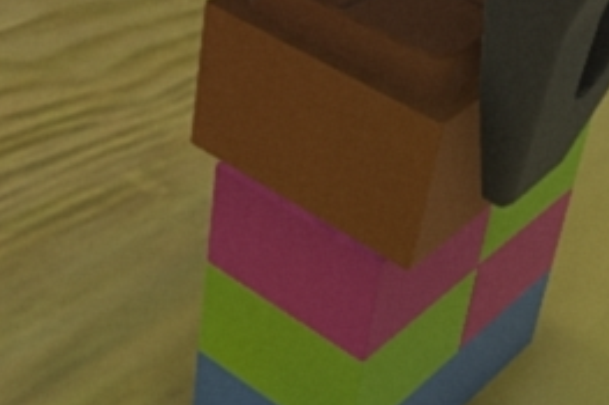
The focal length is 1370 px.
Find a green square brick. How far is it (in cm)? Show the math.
Position in the image: (290, 371)
Edges: (206, 354), (449, 360)
Span in pixels = √((449 − 206)² + (360 − 354)²) = 243 px
True span ≈ 4.1 cm
Depth = focal length × true span / span in pixels = 1370 × 4.1 / 243 = 23.1 cm
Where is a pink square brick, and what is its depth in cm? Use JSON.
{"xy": [512, 264], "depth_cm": 23.9}
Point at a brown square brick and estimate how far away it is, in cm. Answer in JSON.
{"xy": [316, 96], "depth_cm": 14.5}
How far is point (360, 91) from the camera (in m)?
0.141
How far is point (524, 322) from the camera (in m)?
0.259
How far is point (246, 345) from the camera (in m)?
0.218
